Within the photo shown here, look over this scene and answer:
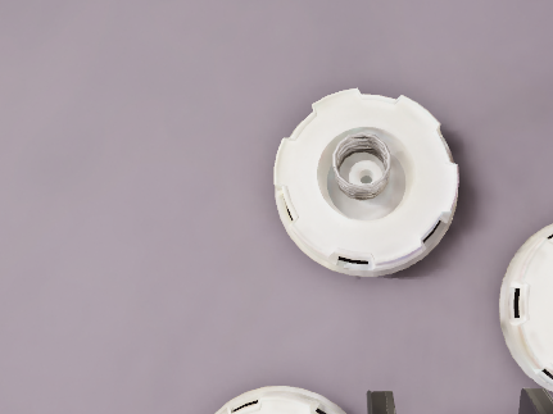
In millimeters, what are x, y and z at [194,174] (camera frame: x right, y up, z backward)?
(-31, 12, -239)

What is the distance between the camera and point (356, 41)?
0.240 m

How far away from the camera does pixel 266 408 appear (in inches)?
7.93

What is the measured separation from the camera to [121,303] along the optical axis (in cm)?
23.3

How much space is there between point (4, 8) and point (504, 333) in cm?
25.3

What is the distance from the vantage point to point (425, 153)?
0.688 ft

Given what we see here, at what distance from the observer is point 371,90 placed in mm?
236

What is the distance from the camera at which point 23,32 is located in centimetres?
26.4

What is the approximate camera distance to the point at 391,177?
223 millimetres

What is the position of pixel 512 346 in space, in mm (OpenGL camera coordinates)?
(83, -47, -209)

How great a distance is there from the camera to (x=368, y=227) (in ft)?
0.680

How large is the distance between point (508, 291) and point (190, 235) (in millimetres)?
116

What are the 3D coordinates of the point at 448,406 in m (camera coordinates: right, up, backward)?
(0.060, -0.069, -0.210)

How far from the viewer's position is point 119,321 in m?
0.232
